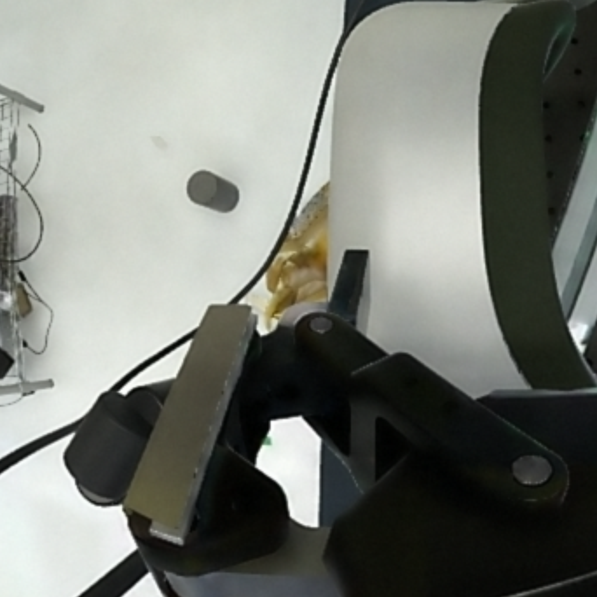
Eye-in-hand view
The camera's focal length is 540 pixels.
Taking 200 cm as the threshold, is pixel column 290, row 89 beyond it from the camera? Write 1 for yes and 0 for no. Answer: 0
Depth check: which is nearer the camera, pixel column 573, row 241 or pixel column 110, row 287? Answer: pixel column 573, row 241
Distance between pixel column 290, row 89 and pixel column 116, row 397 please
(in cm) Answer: roughly 110.9 cm
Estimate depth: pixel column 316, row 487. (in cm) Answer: roughly 116.1 cm
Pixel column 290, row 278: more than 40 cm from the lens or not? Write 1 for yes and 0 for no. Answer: 1
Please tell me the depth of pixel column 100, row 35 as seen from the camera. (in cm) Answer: roughly 136.0 cm
